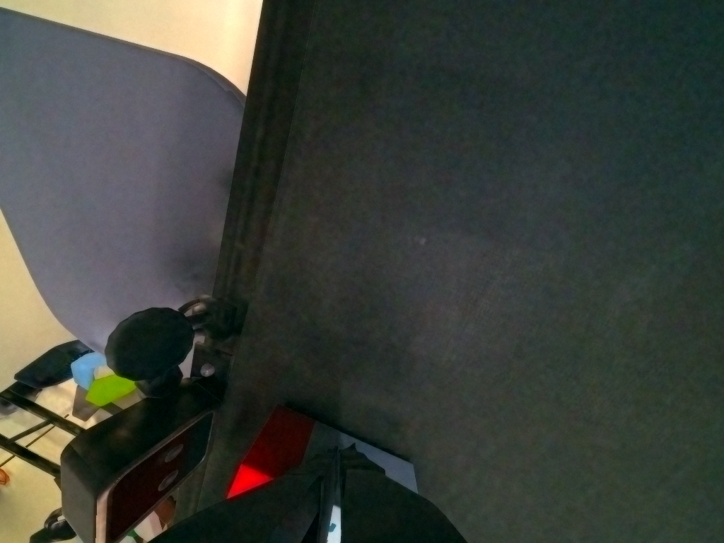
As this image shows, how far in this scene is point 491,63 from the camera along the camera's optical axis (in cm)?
8.0

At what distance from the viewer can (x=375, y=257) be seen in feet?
0.329

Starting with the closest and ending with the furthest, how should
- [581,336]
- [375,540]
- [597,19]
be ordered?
[375,540]
[597,19]
[581,336]

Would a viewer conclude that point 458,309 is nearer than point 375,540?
No

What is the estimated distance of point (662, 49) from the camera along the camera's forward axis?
0.242ft

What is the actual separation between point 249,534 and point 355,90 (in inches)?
5.03

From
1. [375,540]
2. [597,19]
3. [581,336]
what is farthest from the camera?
[581,336]

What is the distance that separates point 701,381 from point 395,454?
14.1 centimetres

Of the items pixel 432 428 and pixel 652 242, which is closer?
pixel 652 242

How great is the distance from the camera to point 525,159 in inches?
3.35

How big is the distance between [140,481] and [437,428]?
13.3 centimetres

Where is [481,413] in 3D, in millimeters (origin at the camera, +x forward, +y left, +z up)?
(111, -60, -71)

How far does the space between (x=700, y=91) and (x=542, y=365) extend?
0.111 m

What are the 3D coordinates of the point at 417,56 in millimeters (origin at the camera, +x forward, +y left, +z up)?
(82, -20, 79)

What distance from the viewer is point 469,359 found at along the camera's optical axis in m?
0.106

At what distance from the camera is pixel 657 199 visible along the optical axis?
8.3cm

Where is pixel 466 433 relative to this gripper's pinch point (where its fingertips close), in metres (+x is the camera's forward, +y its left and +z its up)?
(0.016, -0.064, 0.000)

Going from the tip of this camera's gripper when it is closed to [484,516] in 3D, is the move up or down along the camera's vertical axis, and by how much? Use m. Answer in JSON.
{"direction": "down", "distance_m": 0.054}

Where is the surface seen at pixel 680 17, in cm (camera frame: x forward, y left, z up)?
(7.2, -10.2, 8.2)

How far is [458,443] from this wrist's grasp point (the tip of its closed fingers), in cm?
6.4

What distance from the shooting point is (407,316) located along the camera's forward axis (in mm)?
105

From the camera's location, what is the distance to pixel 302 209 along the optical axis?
0.099 m

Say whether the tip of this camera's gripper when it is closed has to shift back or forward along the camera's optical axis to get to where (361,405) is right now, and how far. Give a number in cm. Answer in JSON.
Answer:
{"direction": "forward", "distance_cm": 2.0}

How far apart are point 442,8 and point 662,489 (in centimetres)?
23.3

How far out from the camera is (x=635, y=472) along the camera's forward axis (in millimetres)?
108

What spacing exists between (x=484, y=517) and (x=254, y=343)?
16.1 centimetres
